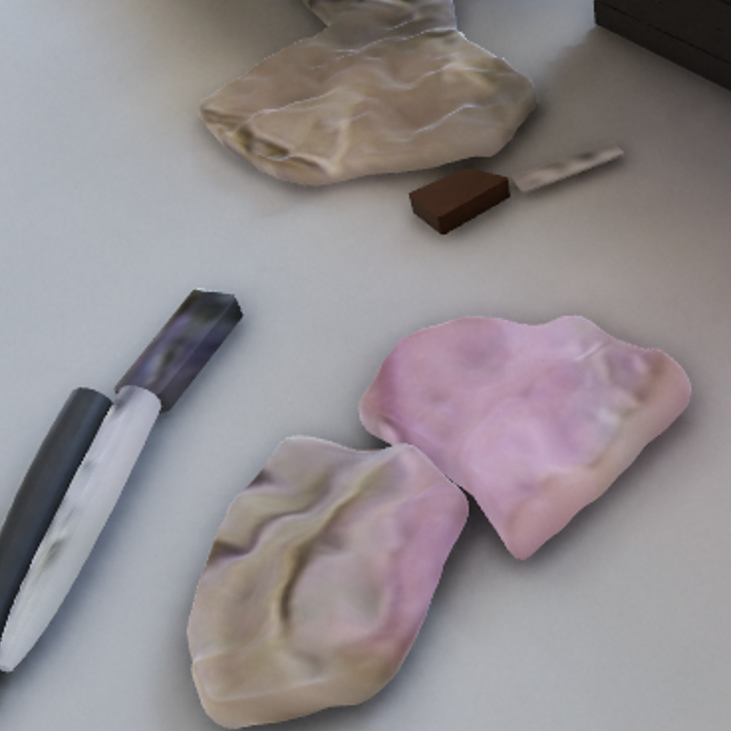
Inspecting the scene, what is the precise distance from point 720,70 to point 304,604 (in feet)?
1.197

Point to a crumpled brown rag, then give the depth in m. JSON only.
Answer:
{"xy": [360, 114], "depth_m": 0.566}

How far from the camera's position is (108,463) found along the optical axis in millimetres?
425

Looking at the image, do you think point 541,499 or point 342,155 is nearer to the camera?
point 541,499

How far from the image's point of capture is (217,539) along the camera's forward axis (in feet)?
1.279

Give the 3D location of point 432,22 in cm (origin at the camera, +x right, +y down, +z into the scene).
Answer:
(4.2, -21.8, 62.8)

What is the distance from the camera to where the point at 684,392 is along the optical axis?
0.386 m

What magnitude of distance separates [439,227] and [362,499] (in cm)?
16.8

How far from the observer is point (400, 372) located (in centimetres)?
42.7

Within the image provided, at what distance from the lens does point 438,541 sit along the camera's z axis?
1.192 feet

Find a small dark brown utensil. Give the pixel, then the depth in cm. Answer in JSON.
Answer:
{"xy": [467, 203], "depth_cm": 49.9}

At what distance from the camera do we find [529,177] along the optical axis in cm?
51.2

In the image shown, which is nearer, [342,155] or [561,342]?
[561,342]

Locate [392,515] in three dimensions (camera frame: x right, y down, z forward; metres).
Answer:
(0.010, 0.055, 0.377)

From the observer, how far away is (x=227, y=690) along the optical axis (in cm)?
34.2

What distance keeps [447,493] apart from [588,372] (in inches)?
3.06

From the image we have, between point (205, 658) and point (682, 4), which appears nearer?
point (205, 658)

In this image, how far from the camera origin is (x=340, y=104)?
577 millimetres
